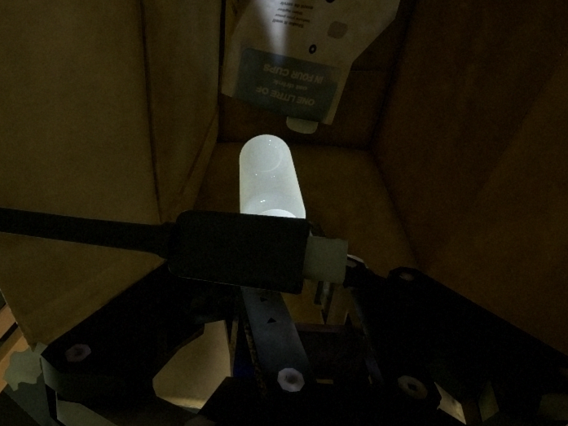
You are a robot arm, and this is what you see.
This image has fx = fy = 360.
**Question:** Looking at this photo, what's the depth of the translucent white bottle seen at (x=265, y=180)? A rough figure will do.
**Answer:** 19cm

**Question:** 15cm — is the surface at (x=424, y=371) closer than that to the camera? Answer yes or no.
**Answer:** Yes

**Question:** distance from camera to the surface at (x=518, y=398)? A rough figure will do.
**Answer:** 9cm

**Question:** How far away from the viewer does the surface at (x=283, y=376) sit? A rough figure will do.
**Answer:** 7cm

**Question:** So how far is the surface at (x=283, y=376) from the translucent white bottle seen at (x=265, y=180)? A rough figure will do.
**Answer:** 12cm

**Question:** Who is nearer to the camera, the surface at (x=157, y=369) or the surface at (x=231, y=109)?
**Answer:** The surface at (x=157, y=369)

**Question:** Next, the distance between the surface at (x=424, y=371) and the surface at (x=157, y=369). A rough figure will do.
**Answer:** 7cm

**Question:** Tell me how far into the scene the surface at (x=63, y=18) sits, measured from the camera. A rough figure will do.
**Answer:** 11cm

